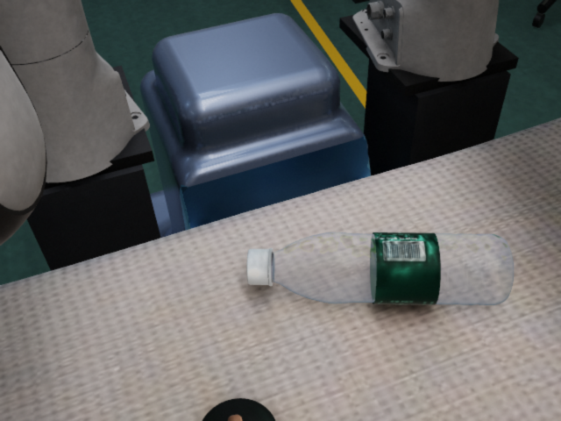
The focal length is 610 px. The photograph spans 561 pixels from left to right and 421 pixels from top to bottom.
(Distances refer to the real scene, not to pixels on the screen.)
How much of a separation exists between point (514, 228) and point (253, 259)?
0.894ft

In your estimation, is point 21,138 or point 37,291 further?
point 37,291

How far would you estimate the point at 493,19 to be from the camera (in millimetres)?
796

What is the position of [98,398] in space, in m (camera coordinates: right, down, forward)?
(-0.148, 0.153, 0.497)

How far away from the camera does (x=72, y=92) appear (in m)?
0.630

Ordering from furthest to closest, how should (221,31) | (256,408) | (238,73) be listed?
(221,31)
(238,73)
(256,408)

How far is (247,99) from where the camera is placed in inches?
29.94

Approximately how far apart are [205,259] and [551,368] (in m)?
0.324

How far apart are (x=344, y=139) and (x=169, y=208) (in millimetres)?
395

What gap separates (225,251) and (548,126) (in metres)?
0.420

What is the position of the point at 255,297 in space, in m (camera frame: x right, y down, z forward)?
(-0.023, 0.081, 0.564)

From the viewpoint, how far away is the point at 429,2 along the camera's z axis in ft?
2.439

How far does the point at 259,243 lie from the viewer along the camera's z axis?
0.613m

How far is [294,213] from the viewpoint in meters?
0.641

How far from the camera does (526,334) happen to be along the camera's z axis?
0.525 metres

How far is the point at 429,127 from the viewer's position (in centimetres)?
83.1
